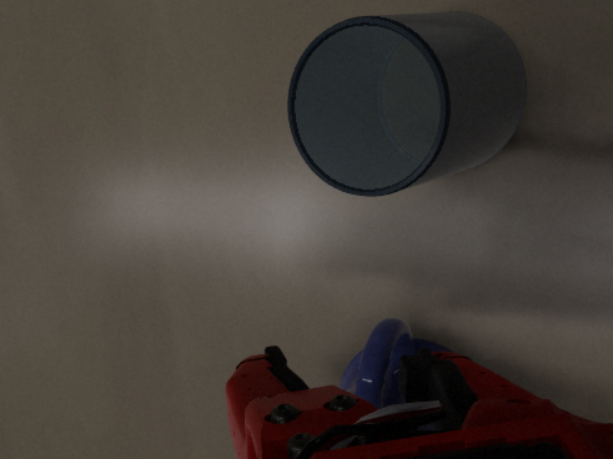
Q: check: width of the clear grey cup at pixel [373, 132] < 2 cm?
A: No.
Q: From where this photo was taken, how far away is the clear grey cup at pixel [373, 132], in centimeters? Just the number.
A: 12
